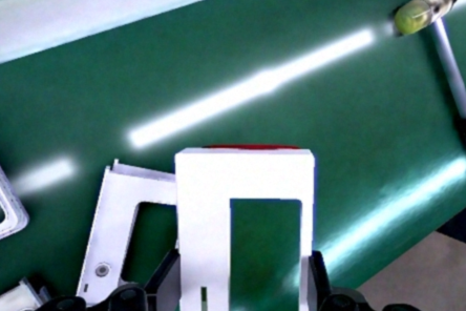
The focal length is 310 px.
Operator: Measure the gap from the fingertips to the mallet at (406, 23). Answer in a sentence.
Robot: From the end effector fingertips to the mallet it is 10.6 inches.
